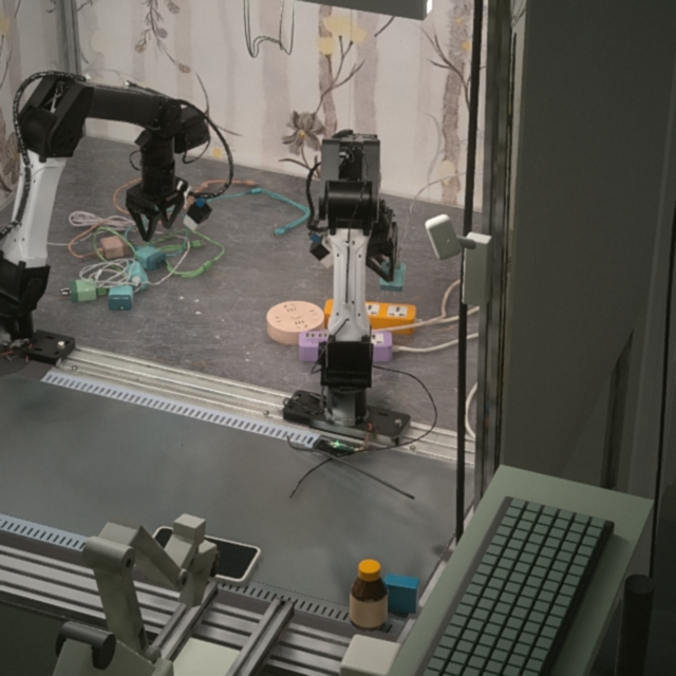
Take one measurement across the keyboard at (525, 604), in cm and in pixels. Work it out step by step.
Actual size ≈ 14.4 cm
Opposite edges: (462, 577), (573, 625)
Size in the image = √((573 − 462)² + (625 − 577)²) = 121 px
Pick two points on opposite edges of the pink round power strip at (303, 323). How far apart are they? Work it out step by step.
Actual size ≈ 9.8 cm
Opposite edges: (267, 323), (324, 323)
Size in the image = 324 − 267 = 57 px
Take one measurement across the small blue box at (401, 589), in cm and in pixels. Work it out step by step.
Actual size ≈ 5.2 cm
Opposite edges: (401, 575), (401, 611)
Size in the image = 611 − 575 = 36 px
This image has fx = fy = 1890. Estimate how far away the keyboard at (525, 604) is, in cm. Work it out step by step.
Distance from the camera = focal length × actual size ÷ size in the image = 1890 × 14.4 ÷ 121 = 224.9 cm
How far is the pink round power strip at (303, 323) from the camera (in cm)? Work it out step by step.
Distance from the camera = focal length × actual size ÷ size in the image = 1890 × 9.8 ÷ 57 = 324.9 cm
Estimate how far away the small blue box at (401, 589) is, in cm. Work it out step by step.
Distance from the camera = focal length × actual size ÷ size in the image = 1890 × 5.2 ÷ 36 = 273.0 cm
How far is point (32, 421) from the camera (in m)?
3.060
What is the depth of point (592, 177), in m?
2.839
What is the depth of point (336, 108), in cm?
372.7
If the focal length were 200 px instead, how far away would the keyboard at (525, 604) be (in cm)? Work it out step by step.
Distance from the camera = focal length × actual size ÷ size in the image = 200 × 14.4 ÷ 121 = 23.8 cm
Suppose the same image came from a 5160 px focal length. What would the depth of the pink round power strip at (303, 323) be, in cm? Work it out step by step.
Distance from the camera = focal length × actual size ÷ size in the image = 5160 × 9.8 ÷ 57 = 887.2 cm
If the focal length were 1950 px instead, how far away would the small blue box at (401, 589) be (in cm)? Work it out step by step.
Distance from the camera = focal length × actual size ÷ size in the image = 1950 × 5.2 ÷ 36 = 281.7 cm
